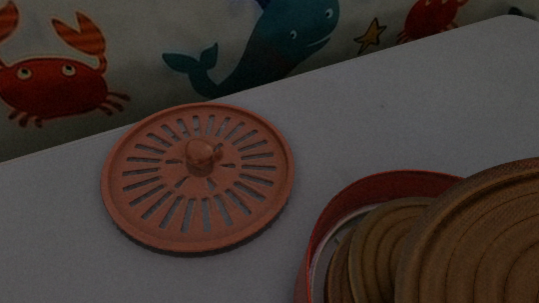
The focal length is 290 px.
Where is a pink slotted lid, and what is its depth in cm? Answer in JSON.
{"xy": [189, 158], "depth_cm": 23.2}
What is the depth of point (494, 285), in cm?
9.2
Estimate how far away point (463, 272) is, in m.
0.096
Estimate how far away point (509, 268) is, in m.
0.093
